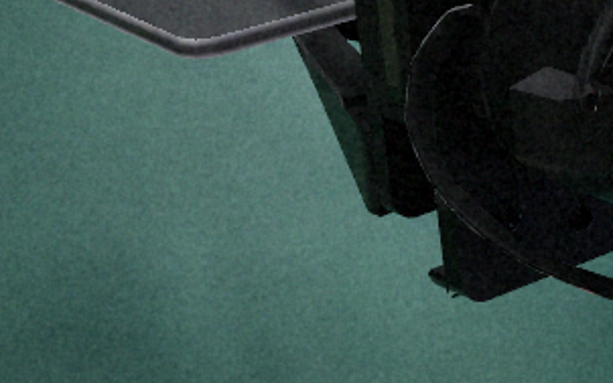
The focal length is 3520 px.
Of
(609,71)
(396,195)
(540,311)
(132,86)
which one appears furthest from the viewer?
(132,86)

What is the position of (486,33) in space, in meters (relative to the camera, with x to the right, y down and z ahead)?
(0.037, -0.032, 0.718)

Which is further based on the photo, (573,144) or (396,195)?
(396,195)

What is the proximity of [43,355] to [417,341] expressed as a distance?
0.10 m

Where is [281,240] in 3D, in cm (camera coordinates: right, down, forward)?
(-0.7, 1.4, 100.8)

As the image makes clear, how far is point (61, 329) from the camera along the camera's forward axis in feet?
3.18

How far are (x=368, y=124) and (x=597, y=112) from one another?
0.271 feet

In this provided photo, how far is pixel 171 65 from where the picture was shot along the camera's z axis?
1103 millimetres

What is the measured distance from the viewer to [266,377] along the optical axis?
0.94m

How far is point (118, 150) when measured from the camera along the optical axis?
1.06m

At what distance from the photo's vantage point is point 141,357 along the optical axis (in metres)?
0.95

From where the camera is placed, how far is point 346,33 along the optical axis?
818 millimetres

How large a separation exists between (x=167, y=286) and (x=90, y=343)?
3.6 centimetres

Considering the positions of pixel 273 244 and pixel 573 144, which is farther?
pixel 273 244

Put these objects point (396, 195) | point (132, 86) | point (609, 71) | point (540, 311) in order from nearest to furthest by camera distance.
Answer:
1. point (609, 71)
2. point (396, 195)
3. point (540, 311)
4. point (132, 86)

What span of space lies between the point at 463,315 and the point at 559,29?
0.28m

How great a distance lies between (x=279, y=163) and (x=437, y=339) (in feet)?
0.36

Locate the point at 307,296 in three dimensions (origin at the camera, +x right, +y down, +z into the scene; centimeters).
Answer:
(0.0, 2.9, 98.1)

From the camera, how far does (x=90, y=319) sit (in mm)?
973

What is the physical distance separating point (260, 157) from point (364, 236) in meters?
0.06

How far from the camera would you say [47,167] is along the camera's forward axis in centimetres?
104.8

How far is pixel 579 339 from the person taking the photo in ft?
3.15

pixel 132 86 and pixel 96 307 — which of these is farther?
pixel 132 86
